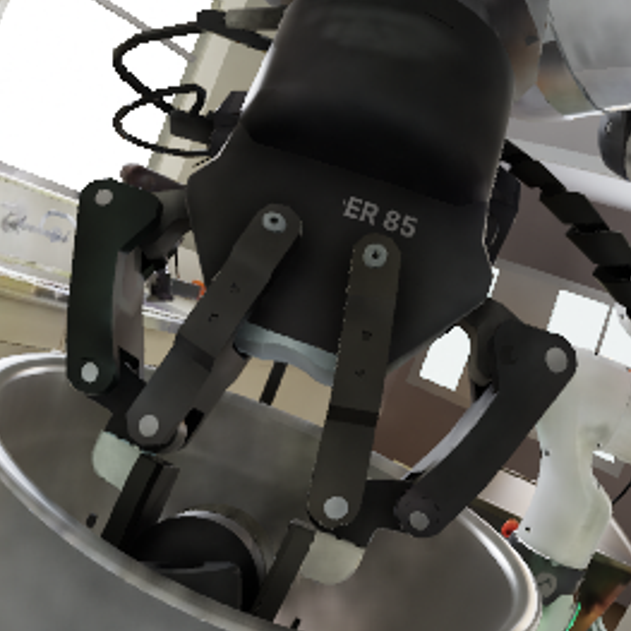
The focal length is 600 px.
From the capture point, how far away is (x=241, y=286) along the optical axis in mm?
140

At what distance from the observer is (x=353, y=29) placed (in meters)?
0.136

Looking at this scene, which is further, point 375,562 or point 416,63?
point 375,562

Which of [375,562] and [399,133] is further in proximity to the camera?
[375,562]

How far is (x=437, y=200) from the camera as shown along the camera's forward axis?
15.1cm

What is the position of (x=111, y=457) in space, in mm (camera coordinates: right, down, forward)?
(-49, 35, 138)

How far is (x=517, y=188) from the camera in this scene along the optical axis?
0.238 meters

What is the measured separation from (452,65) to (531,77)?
0.181 ft

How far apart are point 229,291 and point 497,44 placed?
0.098 meters

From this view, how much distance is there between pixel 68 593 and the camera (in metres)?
0.098

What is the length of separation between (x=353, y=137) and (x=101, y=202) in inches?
2.66

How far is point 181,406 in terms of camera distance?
0.136 metres

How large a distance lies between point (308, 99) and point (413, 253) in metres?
0.045

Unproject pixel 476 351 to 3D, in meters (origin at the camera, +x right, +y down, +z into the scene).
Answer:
(0.040, 0.009, 0.147)

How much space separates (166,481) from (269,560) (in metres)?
0.047

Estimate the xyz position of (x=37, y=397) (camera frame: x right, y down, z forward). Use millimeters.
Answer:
(-91, 28, 183)

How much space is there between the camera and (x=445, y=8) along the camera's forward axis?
13.9cm

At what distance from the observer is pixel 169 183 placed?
689mm

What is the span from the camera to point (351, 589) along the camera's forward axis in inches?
8.99

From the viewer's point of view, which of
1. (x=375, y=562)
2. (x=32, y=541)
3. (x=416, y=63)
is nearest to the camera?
(x=32, y=541)

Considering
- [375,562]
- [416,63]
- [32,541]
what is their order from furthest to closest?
[375,562] → [416,63] → [32,541]

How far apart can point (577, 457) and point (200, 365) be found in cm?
65.3
